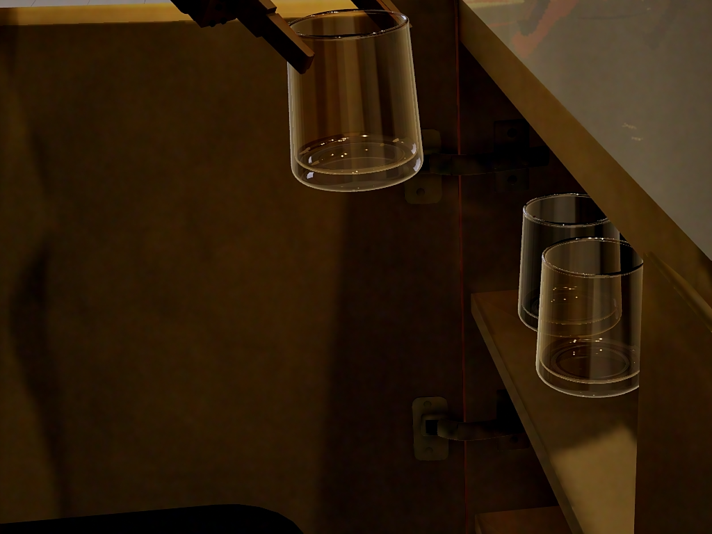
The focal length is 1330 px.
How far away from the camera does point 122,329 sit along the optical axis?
1.10 metres

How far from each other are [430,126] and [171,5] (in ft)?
0.71

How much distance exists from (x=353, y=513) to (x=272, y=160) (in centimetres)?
32.5

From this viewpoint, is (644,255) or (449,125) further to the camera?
(449,125)

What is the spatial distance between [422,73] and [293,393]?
29.2cm

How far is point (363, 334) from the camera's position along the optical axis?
1.09 meters

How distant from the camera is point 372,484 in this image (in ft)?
3.76

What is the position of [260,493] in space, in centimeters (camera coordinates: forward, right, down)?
(115.2, -8.3, 19.6)

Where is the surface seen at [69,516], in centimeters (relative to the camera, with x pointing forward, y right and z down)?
(116.7, -25.1, 21.8)

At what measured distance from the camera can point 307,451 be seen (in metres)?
1.14

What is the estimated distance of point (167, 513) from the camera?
1059mm

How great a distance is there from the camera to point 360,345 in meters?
1.10

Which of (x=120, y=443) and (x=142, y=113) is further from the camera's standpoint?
(x=120, y=443)

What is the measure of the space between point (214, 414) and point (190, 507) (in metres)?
0.09

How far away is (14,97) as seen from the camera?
1026mm

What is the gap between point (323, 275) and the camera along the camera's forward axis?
1.07 m

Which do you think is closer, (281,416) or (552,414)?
(552,414)

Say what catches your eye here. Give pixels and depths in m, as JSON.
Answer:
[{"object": "drinking glass", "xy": [329, 112], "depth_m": 0.739}]
